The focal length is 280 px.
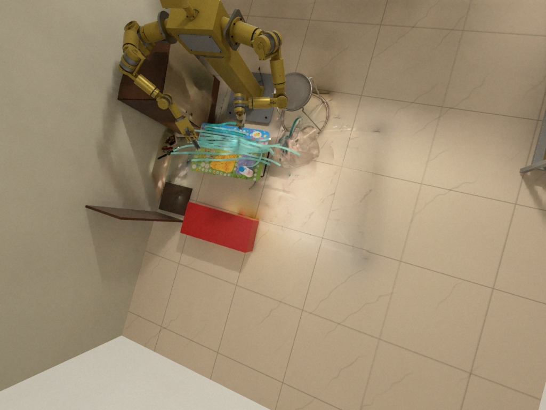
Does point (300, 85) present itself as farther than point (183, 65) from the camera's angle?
No

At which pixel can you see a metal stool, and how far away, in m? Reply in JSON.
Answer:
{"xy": [296, 84], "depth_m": 1.965}

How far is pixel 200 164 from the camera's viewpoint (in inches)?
90.46

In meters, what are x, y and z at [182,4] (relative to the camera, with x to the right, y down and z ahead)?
(-0.451, -1.000, 1.390)

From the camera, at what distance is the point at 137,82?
1636 millimetres

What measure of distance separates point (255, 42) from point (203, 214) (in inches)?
55.71

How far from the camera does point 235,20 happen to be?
1.52m

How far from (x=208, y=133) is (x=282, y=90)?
2.731ft

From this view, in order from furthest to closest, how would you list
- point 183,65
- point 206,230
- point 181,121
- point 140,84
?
point 206,230 > point 183,65 > point 181,121 > point 140,84

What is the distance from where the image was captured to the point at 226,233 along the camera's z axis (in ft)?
7.65

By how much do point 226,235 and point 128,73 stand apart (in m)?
1.32

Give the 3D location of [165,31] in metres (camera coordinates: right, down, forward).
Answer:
(-0.648, -1.044, 1.680)

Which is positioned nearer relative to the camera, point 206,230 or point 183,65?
point 183,65

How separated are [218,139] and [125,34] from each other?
2.911 ft

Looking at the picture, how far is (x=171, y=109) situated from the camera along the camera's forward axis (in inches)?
70.60

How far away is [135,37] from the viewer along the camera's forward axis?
1653 mm

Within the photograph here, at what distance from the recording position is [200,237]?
7.851ft

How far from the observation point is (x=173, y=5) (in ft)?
4.63
